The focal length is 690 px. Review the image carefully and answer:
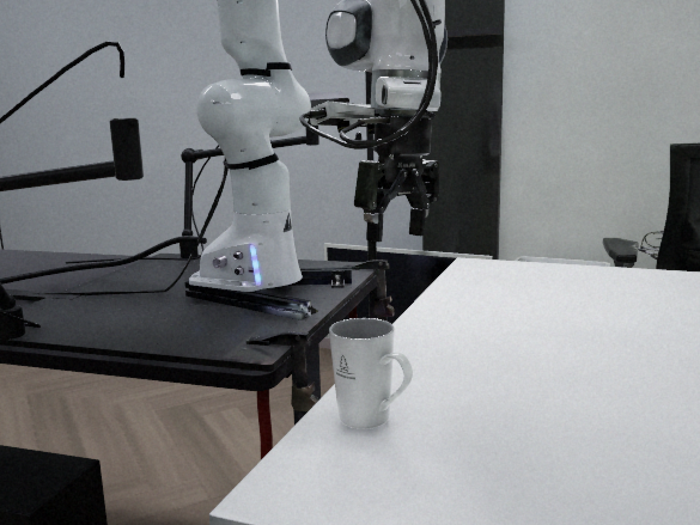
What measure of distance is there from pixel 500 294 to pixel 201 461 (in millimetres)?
1290

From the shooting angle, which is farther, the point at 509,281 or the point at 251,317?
the point at 509,281

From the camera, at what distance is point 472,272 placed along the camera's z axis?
1661 millimetres

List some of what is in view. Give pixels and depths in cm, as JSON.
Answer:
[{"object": "white cup", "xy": [363, 373], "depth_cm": 87.0}]

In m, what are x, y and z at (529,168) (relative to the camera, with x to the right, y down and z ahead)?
(0.720, -0.379, 2.785)

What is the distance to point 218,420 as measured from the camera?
2.575 m

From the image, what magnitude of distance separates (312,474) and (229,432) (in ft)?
5.792

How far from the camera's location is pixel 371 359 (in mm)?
865

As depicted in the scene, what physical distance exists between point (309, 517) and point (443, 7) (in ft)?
2.020

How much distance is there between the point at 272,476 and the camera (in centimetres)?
79.4

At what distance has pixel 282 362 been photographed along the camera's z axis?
1059 millimetres

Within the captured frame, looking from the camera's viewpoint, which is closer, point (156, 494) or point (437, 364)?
point (437, 364)

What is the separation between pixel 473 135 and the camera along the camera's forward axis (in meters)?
2.819

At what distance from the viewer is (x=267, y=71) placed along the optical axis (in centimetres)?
128.2

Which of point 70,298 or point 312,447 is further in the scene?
point 70,298

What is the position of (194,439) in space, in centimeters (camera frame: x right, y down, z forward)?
(-54.8, 62.4, 243.4)

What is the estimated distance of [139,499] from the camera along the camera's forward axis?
6.800 feet

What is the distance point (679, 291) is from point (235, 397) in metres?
1.808
